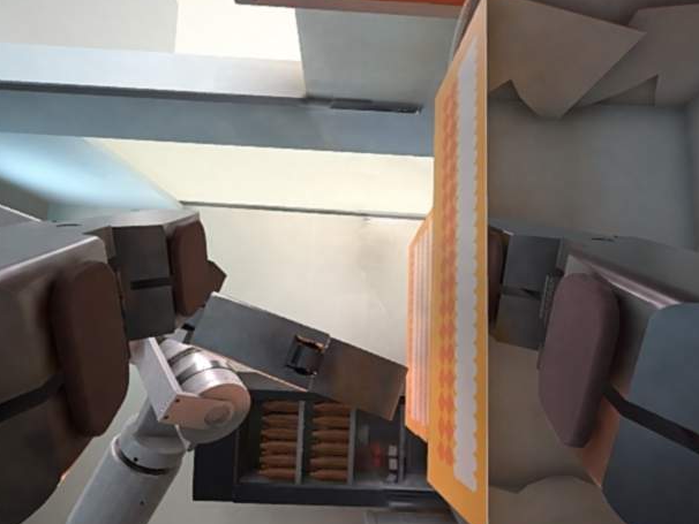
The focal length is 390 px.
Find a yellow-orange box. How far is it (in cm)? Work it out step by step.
Location: (414, 251)
Edges: (411, 430), (413, 239)
Size in pixels = √((413 − 411)² + (430 − 239)²) = 191 px
Real size ≈ 17.0 cm
Distance = focal length × real size ÷ size in pixels = 390 × 17.0 ÷ 191 = 34.7 cm
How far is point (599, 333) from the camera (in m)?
0.060
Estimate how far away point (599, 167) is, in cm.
17.7
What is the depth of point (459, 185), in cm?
14.3
